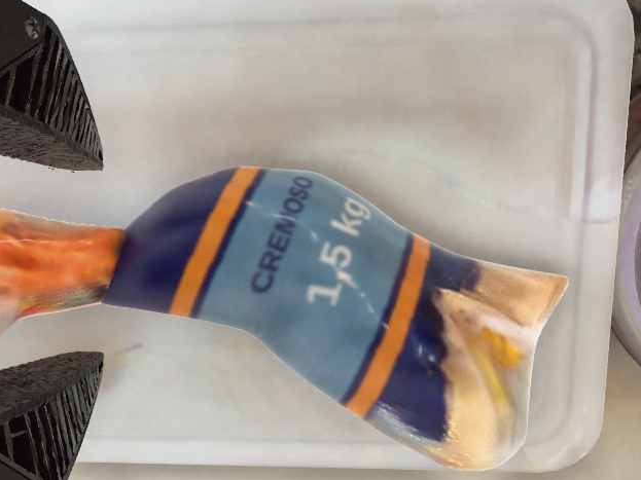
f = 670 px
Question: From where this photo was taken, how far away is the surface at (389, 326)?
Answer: 17.7 cm.

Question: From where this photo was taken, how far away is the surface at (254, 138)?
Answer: 22.8 cm.

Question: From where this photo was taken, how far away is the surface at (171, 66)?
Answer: 22.4 cm.

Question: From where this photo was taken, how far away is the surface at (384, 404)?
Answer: 18.0 cm.

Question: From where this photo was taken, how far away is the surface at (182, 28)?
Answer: 22.2 cm.

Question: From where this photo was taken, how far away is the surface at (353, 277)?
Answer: 18.3 cm.

